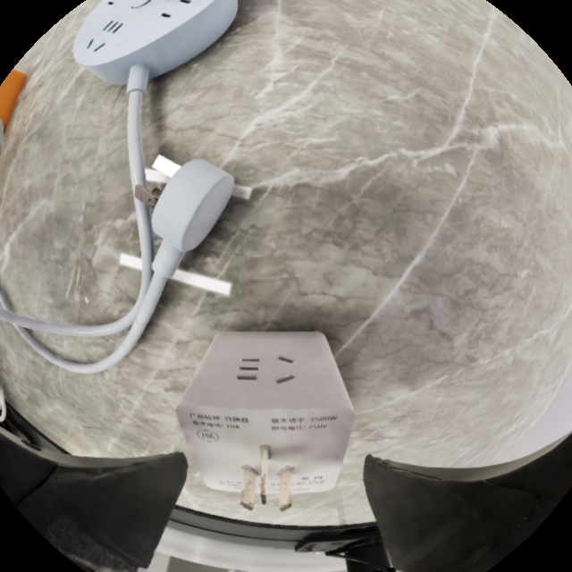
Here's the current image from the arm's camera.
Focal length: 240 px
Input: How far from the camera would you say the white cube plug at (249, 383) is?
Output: 7.9 centimeters
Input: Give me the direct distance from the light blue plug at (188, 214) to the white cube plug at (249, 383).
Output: 6.2 centimeters
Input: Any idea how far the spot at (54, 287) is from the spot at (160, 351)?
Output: 9.8 centimeters
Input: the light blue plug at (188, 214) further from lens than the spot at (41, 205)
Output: No
